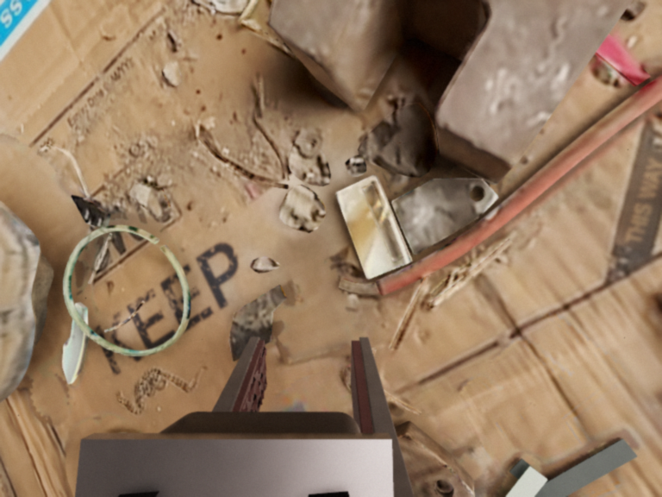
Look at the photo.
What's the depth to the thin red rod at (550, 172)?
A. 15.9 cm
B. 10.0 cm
A. 15.9 cm
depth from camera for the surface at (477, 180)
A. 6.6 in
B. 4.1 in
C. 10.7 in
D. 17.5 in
A. 6.6 in
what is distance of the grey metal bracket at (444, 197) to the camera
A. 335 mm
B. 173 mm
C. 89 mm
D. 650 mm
B. 173 mm
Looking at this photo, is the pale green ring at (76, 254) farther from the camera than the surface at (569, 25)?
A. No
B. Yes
B. Yes
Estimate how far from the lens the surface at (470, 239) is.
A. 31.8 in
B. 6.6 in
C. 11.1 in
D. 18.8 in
B. 6.6 in
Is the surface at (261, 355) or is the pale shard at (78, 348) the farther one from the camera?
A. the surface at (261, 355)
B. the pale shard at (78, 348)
B. the pale shard at (78, 348)
